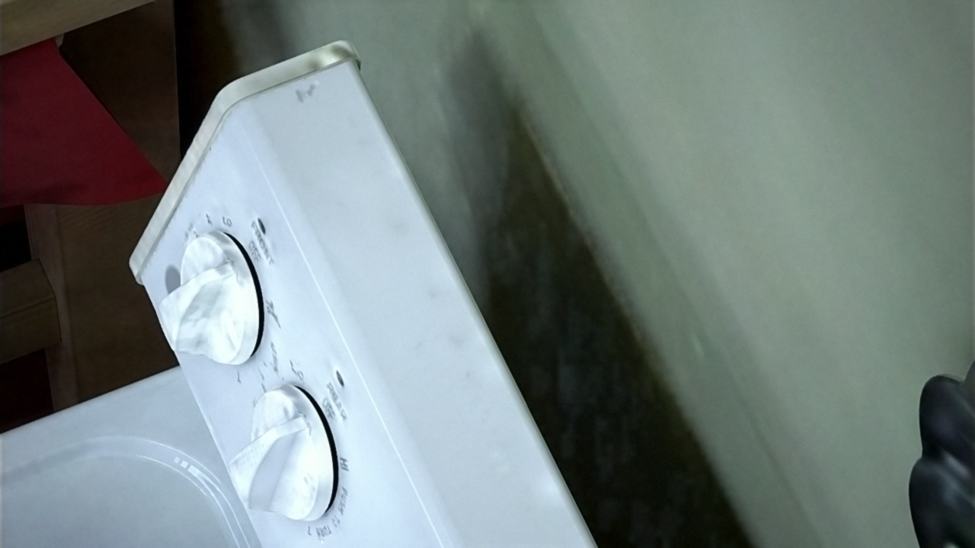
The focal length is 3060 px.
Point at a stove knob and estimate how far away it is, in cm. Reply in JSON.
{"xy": [297, 430], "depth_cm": 115.7}
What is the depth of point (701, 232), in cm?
113.0
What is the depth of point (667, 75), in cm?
110.1
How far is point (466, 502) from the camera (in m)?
1.11
